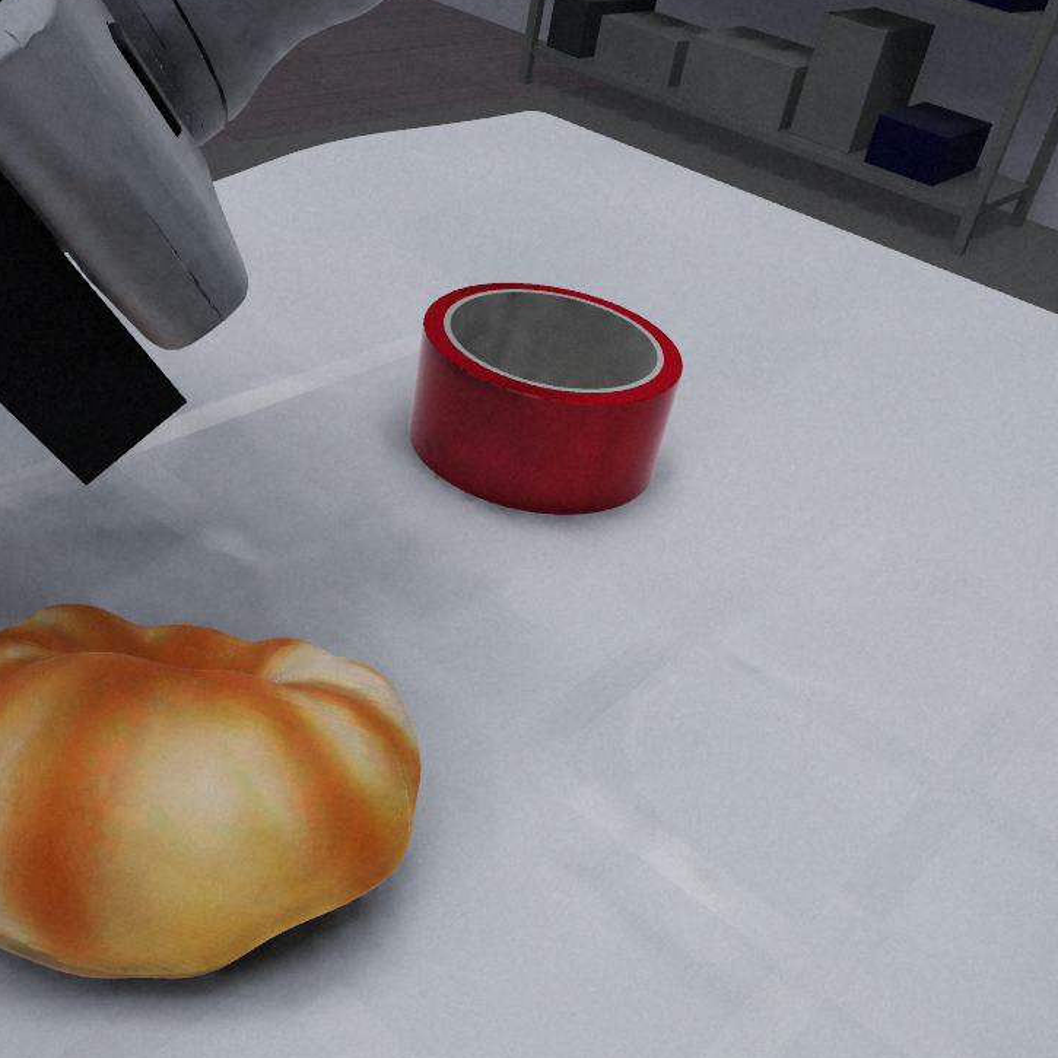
Is the red tape at (504,381) more than 3.7 cm in width? -> yes
